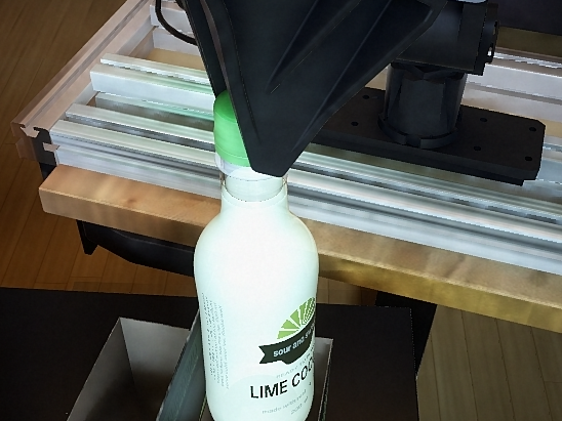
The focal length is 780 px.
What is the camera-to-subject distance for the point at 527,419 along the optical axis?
4.341 ft

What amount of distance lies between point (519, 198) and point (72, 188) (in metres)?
0.370

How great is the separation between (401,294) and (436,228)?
0.059 metres

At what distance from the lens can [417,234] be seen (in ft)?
2.035

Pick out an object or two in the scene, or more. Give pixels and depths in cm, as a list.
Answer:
- green capped bottle (262, 251): 27.7 cm

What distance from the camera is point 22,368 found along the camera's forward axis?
50.9cm

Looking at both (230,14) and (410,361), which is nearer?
(230,14)

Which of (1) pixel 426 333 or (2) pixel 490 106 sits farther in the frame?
(1) pixel 426 333

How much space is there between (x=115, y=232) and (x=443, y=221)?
27.9 centimetres

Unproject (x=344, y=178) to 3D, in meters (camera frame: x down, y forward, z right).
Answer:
(-0.026, 0.640, 0.051)

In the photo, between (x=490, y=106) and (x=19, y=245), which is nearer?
(x=490, y=106)

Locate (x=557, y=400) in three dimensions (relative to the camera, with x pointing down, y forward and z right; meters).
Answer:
(0.330, 1.352, 0.480)

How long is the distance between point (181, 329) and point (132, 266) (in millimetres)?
1203

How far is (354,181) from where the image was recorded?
0.623 m

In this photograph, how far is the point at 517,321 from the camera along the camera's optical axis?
0.602 m

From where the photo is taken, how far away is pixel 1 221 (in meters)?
1.657

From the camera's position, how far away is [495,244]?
0.605 meters

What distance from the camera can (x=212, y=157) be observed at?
644 millimetres
